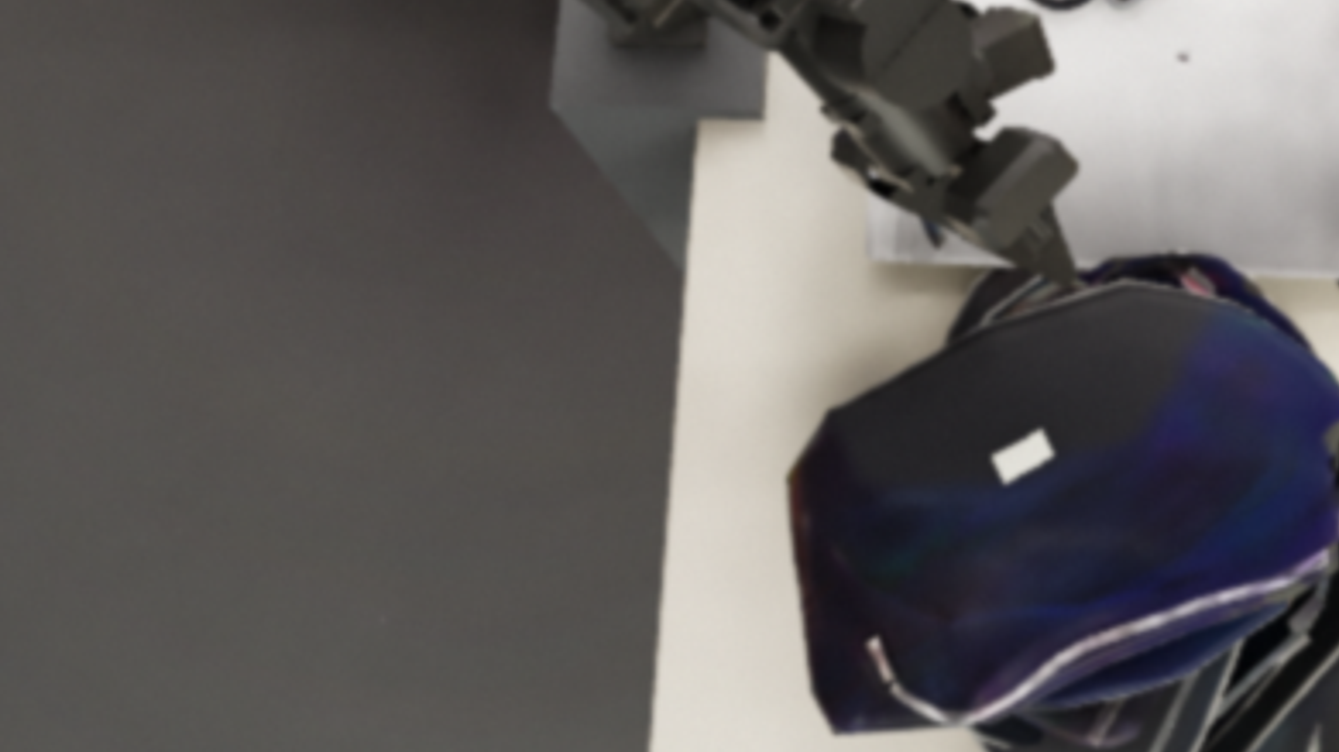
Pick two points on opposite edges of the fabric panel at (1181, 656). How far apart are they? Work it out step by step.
True size ≈ 12.7 cm
Edge pixels: (1055, 707), (1270, 621)
Apparent size = √((1270 − 1055)² + (707 − 621)²) = 232 px
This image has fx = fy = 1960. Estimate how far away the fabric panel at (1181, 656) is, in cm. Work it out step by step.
Distance = focal length × true size / apparent size = 1960 × 12.7 / 232 = 107.3 cm
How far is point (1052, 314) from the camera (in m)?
1.128
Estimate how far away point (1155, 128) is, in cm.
123.0
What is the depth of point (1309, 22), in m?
1.236
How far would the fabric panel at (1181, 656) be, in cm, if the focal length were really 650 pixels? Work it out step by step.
Distance = focal length × true size / apparent size = 650 × 12.7 / 232 = 35.6 cm
